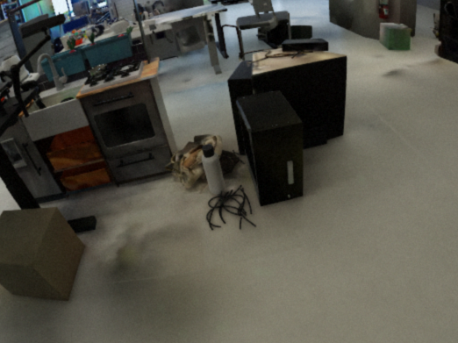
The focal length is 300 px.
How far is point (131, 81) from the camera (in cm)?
122.9
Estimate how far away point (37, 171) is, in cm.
131.3
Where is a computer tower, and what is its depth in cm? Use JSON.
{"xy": [275, 169], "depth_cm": 118.7}
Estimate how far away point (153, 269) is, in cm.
107.3
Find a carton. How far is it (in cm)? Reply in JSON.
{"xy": [34, 243], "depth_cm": 88.3}
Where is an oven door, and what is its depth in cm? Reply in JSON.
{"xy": [135, 119], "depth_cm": 136.6}
